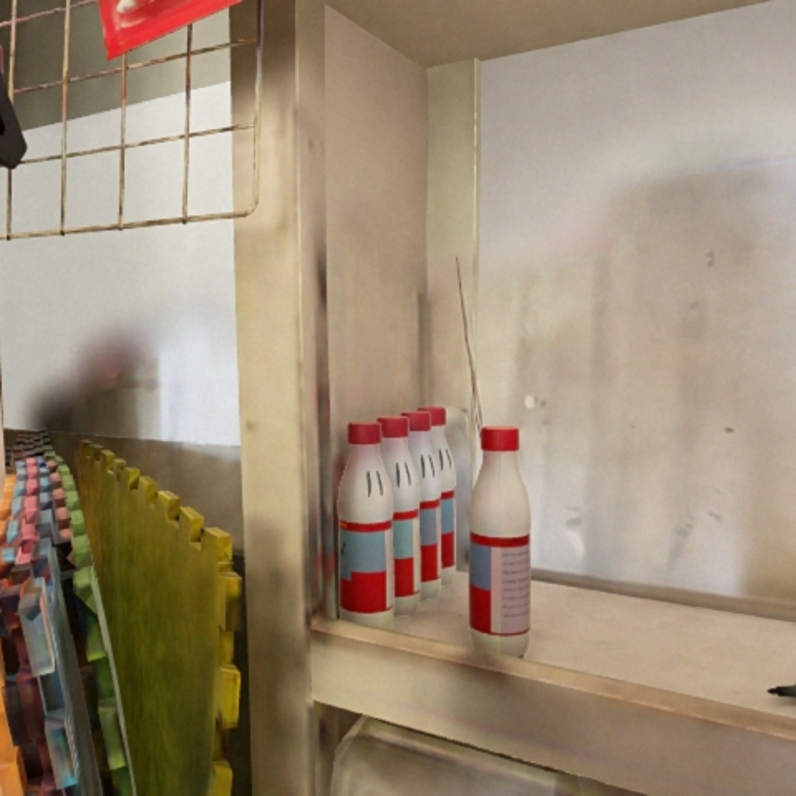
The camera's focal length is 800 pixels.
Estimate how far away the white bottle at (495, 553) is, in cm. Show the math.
Real span ≈ 3.9 cm
Endpoints: (469, 553), (530, 553)
Span in the image = 530 - 469 = 61 px
Distance = focal length × real span / span in the image = 800 × 3.9 / 61 = 51.1 cm
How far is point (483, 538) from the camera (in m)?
0.527
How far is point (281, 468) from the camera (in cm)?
52.4
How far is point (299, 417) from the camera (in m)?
0.513
